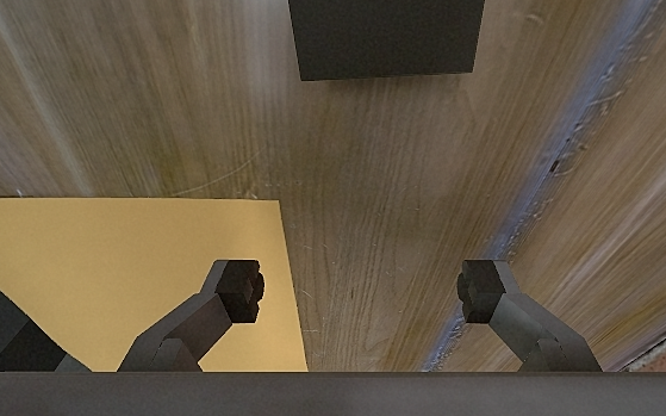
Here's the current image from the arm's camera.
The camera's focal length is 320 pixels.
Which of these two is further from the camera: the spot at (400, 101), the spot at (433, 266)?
the spot at (433, 266)
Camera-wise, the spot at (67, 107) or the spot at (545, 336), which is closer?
the spot at (545, 336)
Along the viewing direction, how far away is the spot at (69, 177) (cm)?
27.2 centimeters
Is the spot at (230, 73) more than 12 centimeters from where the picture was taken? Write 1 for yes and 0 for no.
1
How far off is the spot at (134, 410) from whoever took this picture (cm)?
7.1 centimeters
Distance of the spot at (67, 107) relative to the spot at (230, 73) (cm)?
11.4 centimeters
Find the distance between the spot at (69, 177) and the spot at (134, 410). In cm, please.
26.1 centimeters
